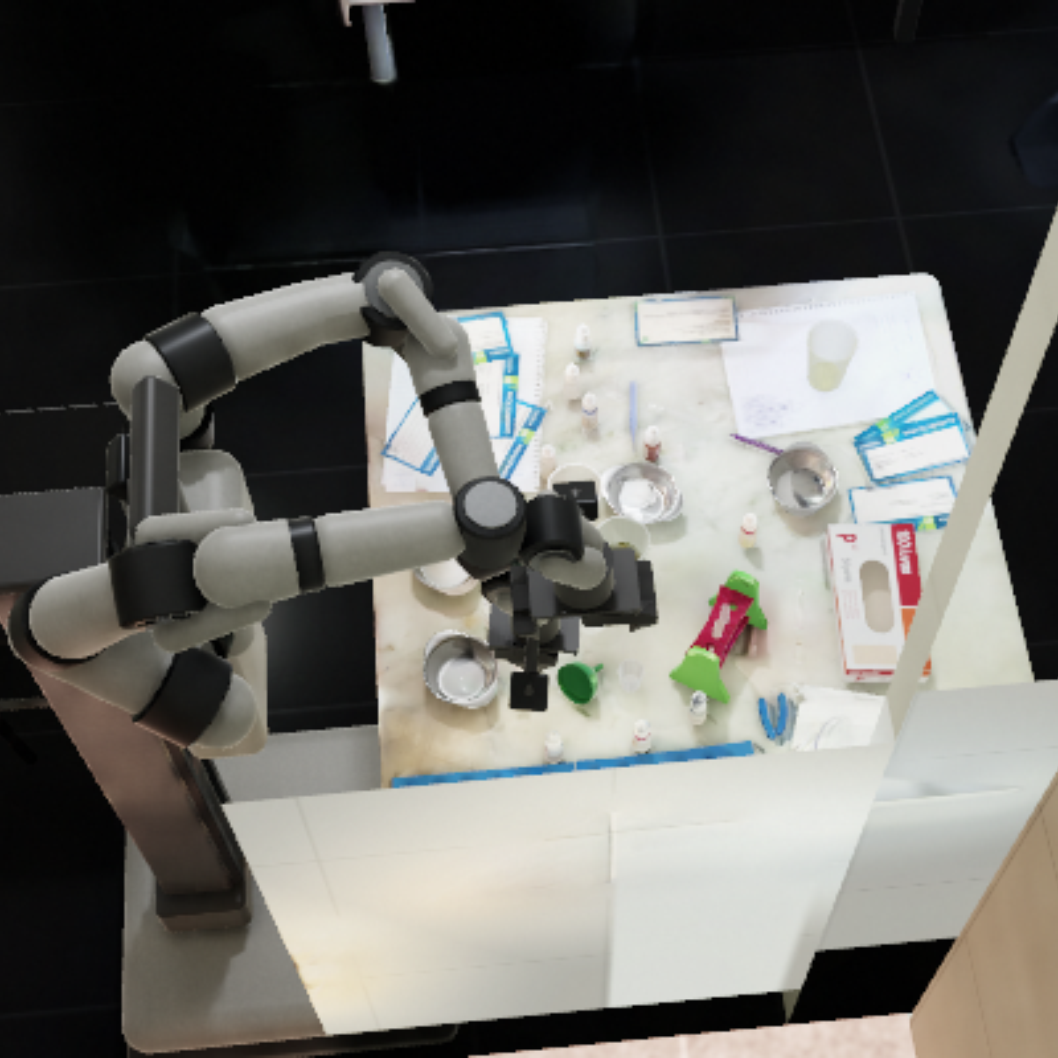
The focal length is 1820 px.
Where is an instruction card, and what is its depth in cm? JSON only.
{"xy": [673, 329], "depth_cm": 248.6}
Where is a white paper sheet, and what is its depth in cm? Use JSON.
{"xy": [866, 387], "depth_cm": 243.8}
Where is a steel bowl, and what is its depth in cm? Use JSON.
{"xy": [662, 503], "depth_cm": 234.9}
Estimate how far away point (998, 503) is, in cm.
328.1
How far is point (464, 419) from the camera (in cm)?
189.5
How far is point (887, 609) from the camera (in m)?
2.272
